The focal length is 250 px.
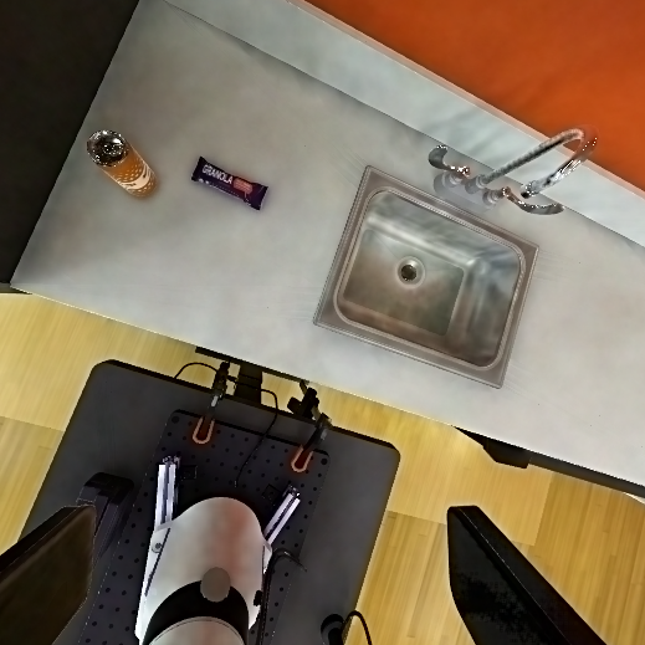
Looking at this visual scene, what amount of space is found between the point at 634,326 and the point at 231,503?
3.462 ft

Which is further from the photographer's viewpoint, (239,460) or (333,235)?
(333,235)

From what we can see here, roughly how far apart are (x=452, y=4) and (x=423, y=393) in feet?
2.19

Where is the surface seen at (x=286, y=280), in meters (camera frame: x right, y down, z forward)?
(-0.079, -0.095, 0.488)

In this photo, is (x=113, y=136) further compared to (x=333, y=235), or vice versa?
(x=333, y=235)

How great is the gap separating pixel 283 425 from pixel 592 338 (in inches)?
31.59

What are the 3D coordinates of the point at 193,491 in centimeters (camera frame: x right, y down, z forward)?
(-22.8, 28.0, 44.5)

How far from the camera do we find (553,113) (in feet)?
1.46

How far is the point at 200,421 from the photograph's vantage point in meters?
0.43

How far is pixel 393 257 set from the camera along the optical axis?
666 mm

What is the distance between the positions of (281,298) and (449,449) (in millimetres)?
1660

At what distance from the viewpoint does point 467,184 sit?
53.8 cm

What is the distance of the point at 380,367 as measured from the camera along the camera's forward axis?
559 millimetres

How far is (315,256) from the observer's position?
1.634 ft

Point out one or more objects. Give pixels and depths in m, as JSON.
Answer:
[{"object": "orange drink can", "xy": [108, 143], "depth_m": 0.303}, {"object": "purple snack bar", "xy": [213, 175], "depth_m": 0.414}, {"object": "faucet spout", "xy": [588, 146], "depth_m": 0.337}]

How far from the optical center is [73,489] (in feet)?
1.34

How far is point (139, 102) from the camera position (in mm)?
383
